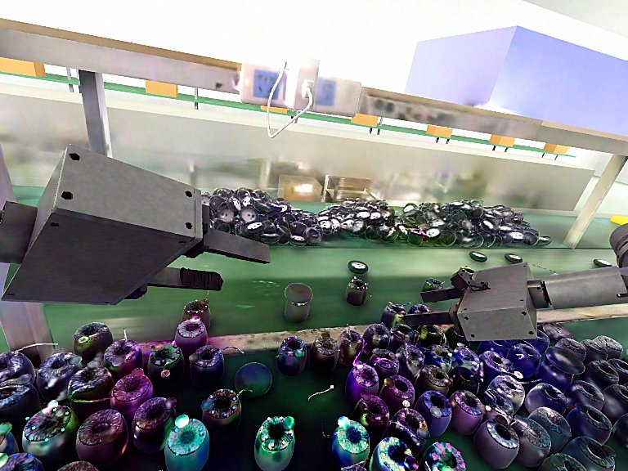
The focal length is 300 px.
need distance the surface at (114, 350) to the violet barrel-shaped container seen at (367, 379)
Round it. Roughly 39 centimeters
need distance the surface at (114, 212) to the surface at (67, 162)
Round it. Roughly 4 centimeters
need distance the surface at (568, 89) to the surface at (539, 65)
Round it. Roughly 10 centimeters
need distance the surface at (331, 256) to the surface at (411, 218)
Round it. Roughly 52 centimeters
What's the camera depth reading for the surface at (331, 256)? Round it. Roughly 95 centimeters
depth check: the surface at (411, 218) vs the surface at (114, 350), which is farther The surface at (411, 218)
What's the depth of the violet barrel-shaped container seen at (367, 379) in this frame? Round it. Roughly 49 centimeters
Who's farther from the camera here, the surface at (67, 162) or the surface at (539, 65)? The surface at (539, 65)
